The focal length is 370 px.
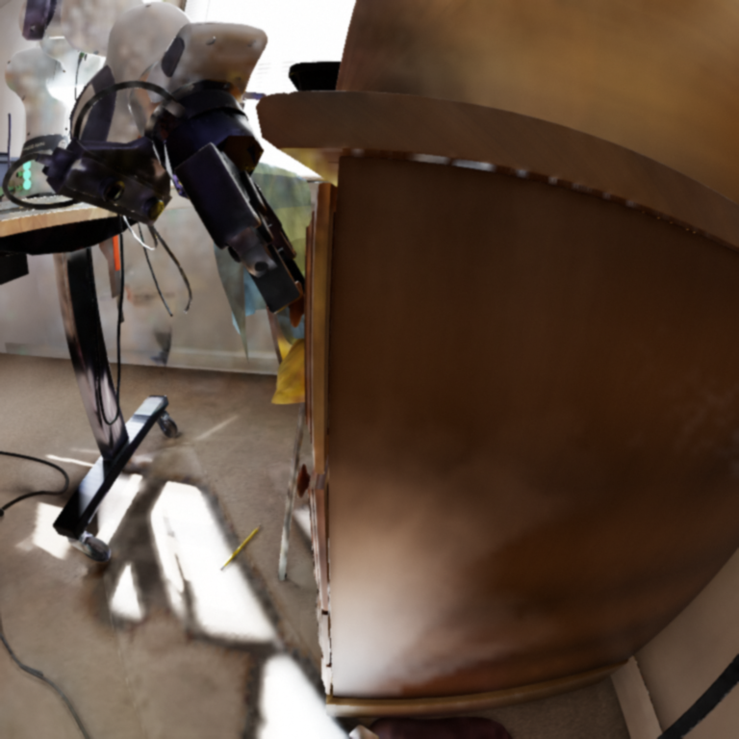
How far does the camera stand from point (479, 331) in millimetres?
165

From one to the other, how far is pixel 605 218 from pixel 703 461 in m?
0.221

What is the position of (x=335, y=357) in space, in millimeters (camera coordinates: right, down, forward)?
(-16, -6, 173)

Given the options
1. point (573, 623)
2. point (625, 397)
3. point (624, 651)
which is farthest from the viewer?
point (624, 651)

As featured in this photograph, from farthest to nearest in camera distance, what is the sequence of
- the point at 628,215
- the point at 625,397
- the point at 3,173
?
the point at 3,173 > the point at 625,397 > the point at 628,215

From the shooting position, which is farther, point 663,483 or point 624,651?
point 624,651

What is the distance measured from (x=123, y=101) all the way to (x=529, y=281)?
34.2 cm

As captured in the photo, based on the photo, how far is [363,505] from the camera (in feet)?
0.695

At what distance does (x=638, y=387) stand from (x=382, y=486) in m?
0.164

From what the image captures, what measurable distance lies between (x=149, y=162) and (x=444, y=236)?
24.4 centimetres

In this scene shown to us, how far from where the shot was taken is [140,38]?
16.6cm

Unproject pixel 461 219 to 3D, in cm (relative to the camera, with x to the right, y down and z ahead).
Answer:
(3.9, -6.4, 14.5)

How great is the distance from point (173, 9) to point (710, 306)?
475 millimetres

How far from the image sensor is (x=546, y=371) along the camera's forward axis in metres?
0.173

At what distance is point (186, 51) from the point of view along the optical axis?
0.485 feet

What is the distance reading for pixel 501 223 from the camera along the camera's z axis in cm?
14.5

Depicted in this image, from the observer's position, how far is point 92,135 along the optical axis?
213mm

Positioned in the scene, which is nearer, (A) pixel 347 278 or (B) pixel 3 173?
(A) pixel 347 278

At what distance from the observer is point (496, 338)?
0.166 m

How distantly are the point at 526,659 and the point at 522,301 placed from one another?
46.0 cm

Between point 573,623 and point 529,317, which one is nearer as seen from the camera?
point 529,317

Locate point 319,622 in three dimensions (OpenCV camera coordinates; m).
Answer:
(-0.048, 0.246, 0.296)

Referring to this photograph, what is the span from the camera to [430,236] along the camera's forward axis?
0.149m
